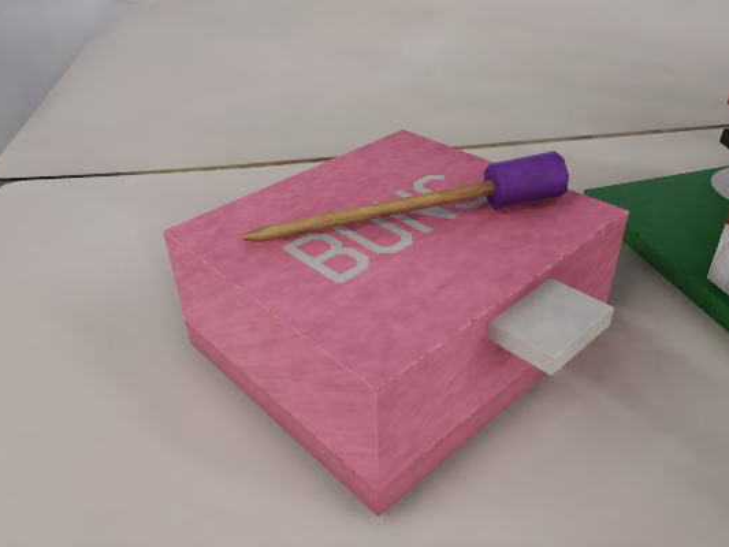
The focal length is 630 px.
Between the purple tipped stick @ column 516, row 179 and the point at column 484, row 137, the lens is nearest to the purple tipped stick @ column 516, row 179.
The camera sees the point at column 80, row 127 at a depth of three hundred eighty millimetres.
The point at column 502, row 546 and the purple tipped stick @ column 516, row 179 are ninety-eight millimetres apart.
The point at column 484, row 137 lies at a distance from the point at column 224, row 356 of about two hundred thirteen millimetres.
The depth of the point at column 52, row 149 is three hundred fifty-five millimetres.
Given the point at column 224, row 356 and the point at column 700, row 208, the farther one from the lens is the point at column 700, row 208.
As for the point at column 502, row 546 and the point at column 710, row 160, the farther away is the point at column 710, row 160.
